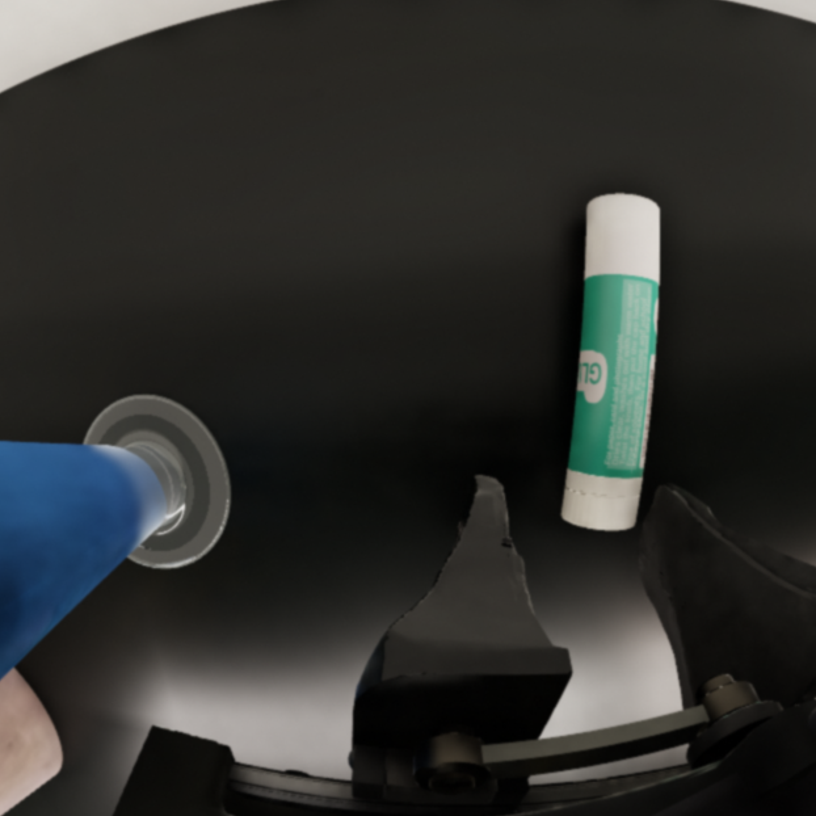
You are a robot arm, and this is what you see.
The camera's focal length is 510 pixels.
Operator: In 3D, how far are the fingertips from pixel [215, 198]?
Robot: about 5.0 inches
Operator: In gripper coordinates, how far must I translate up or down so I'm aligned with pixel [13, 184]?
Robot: up by 3.5 inches
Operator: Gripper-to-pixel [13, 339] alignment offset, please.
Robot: left by 6.8 inches, then up by 1.5 inches
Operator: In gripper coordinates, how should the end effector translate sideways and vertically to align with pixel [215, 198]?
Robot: left by 3.8 inches, then up by 2.9 inches
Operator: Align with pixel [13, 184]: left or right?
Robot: left
